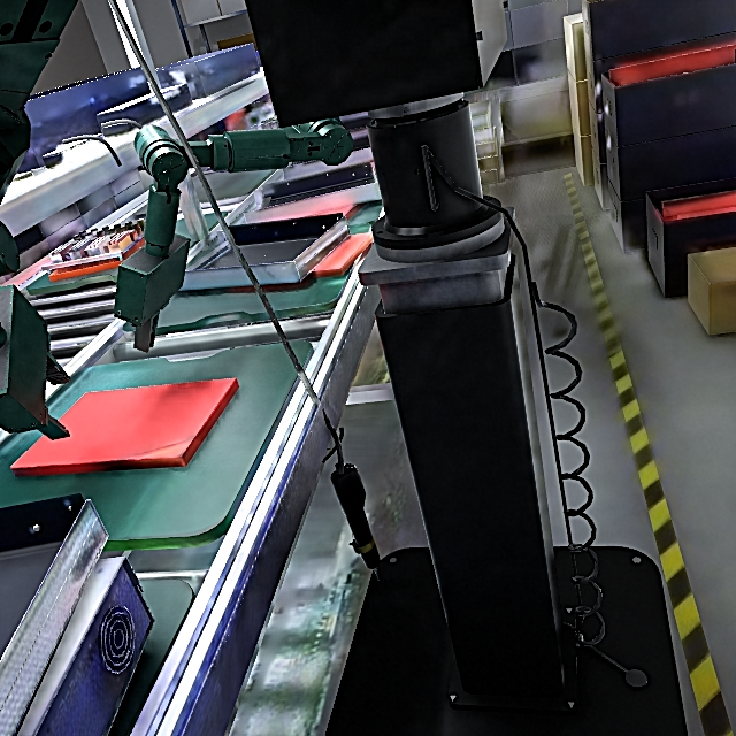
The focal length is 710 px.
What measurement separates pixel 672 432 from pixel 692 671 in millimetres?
798

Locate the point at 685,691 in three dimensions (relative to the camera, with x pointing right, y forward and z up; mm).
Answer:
(599, 1347, -610)

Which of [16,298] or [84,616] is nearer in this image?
[84,616]

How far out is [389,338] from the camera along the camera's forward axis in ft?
2.429

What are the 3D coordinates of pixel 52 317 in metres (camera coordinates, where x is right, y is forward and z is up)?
(-0.775, 1.754, 0.123)

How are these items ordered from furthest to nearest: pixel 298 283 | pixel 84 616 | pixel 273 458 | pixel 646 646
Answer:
pixel 298 283, pixel 646 646, pixel 273 458, pixel 84 616

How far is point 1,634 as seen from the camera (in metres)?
0.601

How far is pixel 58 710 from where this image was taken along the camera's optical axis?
1.783 ft

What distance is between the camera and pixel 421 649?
1.096 meters

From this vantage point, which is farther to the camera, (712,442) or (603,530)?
(712,442)

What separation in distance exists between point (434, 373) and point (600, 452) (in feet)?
4.664

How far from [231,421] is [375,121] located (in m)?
0.526

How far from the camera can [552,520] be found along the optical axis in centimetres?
182.6

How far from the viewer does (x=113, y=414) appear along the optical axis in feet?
3.668

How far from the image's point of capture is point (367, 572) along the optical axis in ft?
5.931

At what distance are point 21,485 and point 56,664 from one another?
1.736 feet

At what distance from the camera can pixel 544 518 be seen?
0.886 meters

